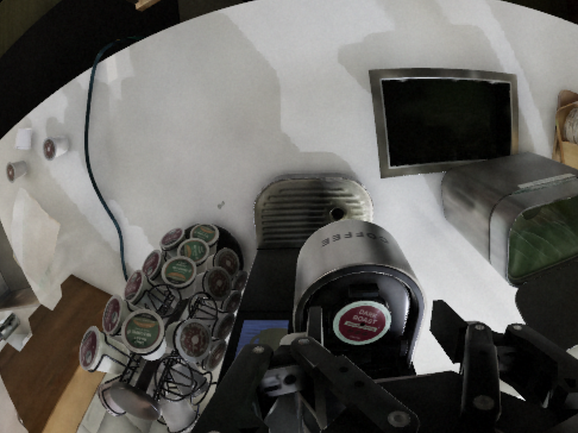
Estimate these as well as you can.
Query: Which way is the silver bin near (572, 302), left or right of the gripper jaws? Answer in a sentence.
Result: Aligning the TCP with the silver bin near (572, 302) requires a shift to the right.
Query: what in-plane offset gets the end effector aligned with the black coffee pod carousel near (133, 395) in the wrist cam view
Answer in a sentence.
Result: Getting the TCP in line with the black coffee pod carousel near (133, 395) takes 229 mm left and 119 mm down.
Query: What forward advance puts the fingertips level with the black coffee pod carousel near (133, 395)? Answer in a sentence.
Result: The forward distance from the fingertips along the approach axis to the black coffee pod carousel near (133, 395) is 39 mm.
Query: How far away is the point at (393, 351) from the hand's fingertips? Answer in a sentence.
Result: The Euclidean distance from the gripper fingertips to the point at (393, 351) is 135 mm.
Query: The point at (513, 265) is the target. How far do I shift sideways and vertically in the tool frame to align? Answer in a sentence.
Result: Aligning the claw with the point at (513, 265) in the gripper's frame takes 251 mm right and 26 mm down.
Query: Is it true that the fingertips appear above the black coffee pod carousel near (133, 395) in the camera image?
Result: Yes.
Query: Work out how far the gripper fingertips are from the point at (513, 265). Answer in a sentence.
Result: Distance from the claw tips to the point at (513, 265) is estimated at 316 mm.
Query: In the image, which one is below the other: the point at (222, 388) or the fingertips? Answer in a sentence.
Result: The point at (222, 388) appears below the fingertips in the image.
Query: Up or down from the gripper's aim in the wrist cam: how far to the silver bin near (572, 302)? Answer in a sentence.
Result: The gripper's vertical error to the silver bin near (572, 302), expressed in its own frame, is 56 mm down.
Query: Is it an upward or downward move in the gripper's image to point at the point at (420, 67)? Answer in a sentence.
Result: To point right at the point at (420, 67), the image-frame shift for the gripper is up.
